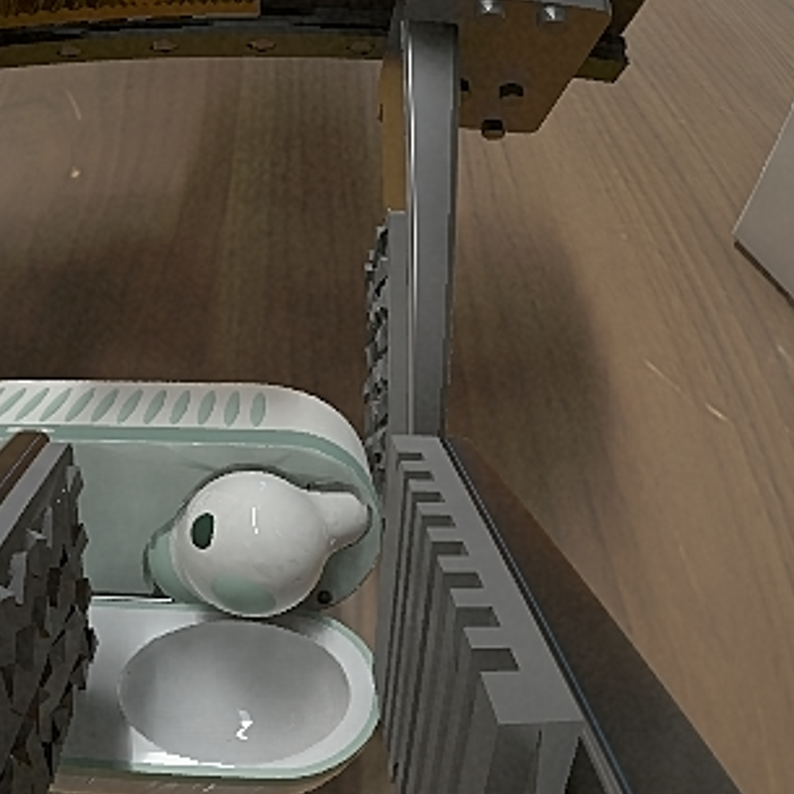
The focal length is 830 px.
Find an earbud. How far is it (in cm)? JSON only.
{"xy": [266, 553], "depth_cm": 7.6}
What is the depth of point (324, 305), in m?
0.19
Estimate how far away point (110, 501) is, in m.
0.09
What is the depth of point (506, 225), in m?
0.21
